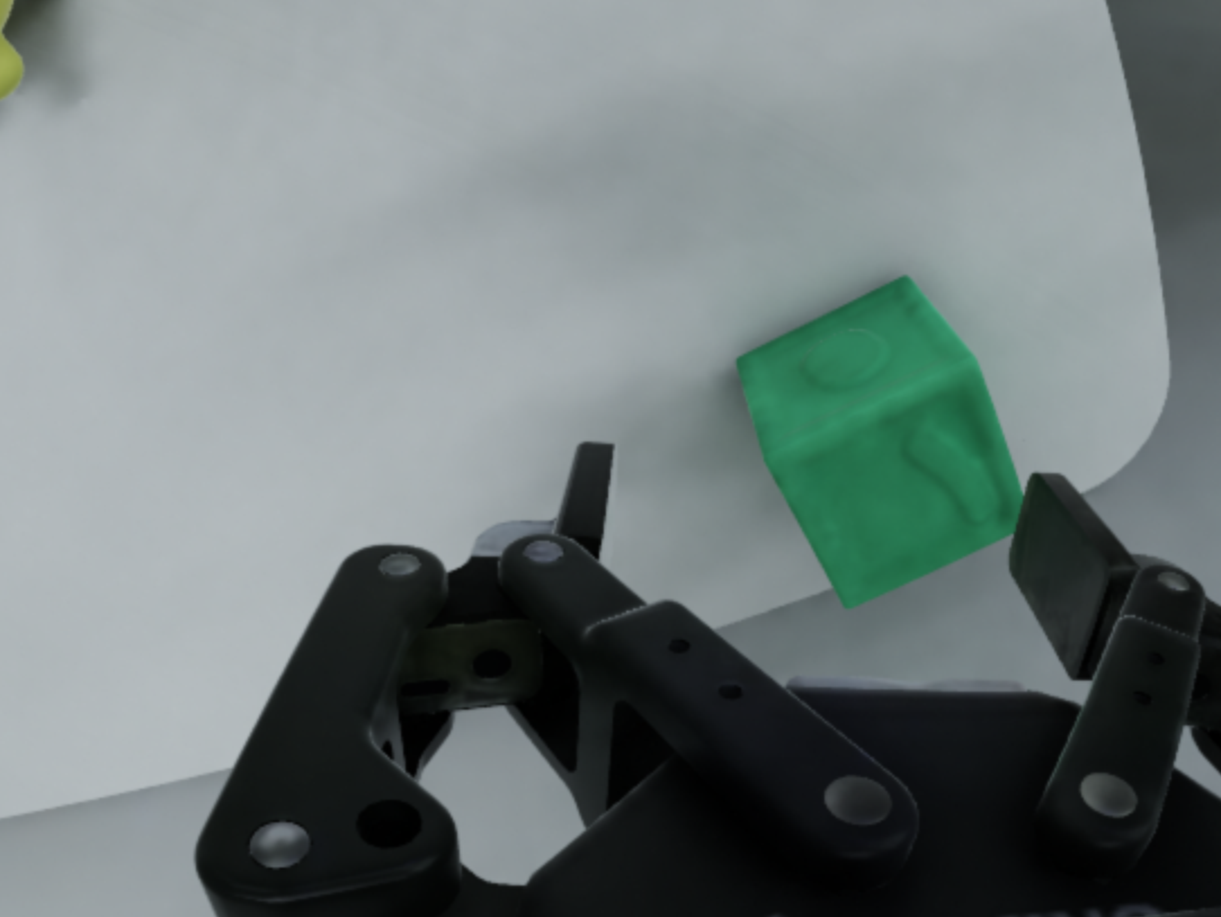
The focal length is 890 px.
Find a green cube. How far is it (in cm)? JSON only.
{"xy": [890, 442], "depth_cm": 19.7}
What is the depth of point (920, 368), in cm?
19.3
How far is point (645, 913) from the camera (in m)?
0.07
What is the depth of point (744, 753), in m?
0.08
